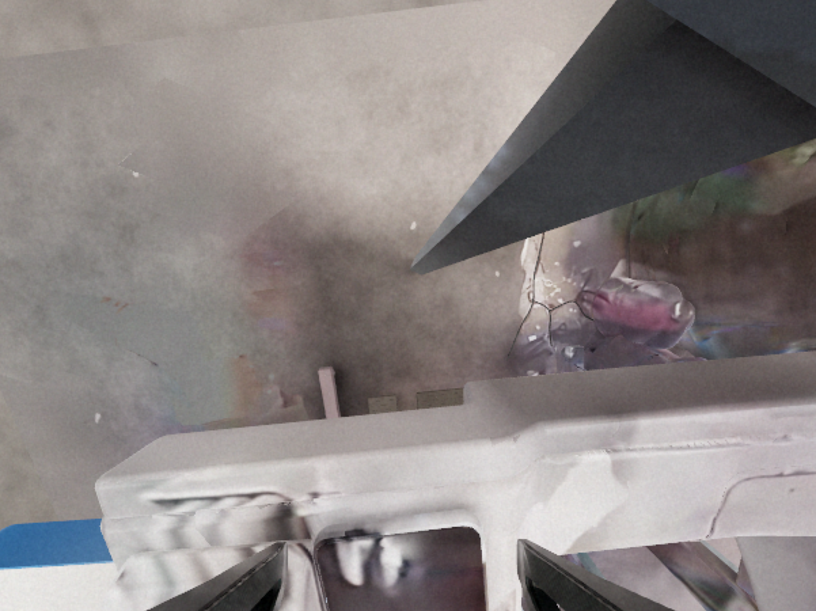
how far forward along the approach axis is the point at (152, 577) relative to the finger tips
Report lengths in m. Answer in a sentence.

Projected onto the approach axis, the distance from the fingertips to the point at (152, 577) comes to 0.012 m.

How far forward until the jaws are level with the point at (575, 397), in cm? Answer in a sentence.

Measured along the approach axis, the fingertips are short of the point at (575, 397) by 4.9 cm.

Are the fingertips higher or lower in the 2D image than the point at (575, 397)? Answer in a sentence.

The fingertips are lower in the 2D image.

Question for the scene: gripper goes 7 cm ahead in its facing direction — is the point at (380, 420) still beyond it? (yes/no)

no

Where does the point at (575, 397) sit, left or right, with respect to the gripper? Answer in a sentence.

To reach the point at (575, 397), the hand has to go right.

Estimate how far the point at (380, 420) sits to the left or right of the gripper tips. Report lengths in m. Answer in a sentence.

The horizontal offset in the image from the tool tip to the point at (380, 420) is 0.012 m left.

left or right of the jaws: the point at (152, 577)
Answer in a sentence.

To reach the point at (152, 577), the hand has to go left.

